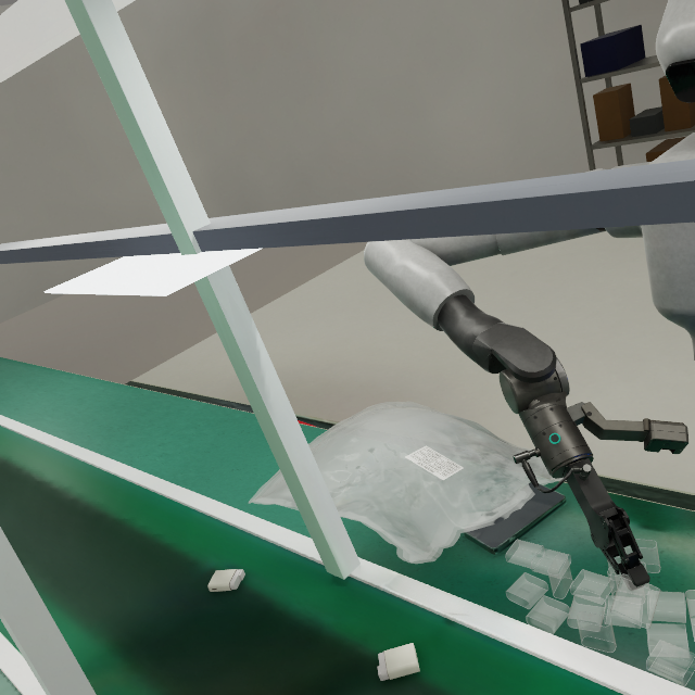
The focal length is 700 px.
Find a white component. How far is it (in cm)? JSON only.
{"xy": [397, 668], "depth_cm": 91.3}
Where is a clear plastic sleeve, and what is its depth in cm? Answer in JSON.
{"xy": [522, 554], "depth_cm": 103.2}
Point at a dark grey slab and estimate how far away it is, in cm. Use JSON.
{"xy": [521, 523], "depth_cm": 110.1}
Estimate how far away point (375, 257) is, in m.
1.079
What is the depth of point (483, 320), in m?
0.942
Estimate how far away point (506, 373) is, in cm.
88.6
